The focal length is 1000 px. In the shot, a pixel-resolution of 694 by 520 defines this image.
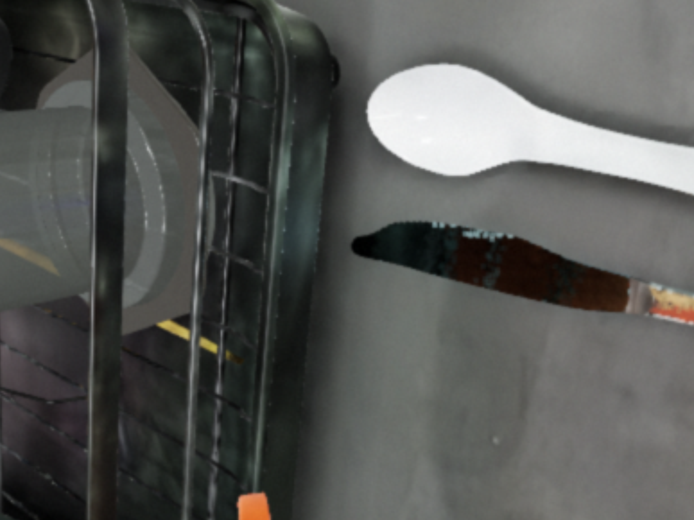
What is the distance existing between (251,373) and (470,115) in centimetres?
13.0

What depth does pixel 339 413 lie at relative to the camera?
37.9cm

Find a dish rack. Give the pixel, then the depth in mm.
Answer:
(110, 110), 241 mm

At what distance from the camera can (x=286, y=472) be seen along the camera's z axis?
36.5cm

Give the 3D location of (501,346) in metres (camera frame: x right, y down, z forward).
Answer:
(0.049, 0.028, 0.326)

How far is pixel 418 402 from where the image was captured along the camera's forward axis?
0.35 metres

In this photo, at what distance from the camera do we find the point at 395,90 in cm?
32.0

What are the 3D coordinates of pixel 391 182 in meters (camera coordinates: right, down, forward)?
(0.015, -0.026, 0.344)

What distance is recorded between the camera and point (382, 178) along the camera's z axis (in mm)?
347

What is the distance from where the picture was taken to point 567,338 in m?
0.31

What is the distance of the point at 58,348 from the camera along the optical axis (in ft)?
1.55

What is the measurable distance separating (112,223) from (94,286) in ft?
0.06

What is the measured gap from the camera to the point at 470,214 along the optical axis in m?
0.33

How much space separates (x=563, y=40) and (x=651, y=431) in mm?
116

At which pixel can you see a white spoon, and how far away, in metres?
(447, 110), 0.320 metres

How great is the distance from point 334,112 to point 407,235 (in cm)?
5.3
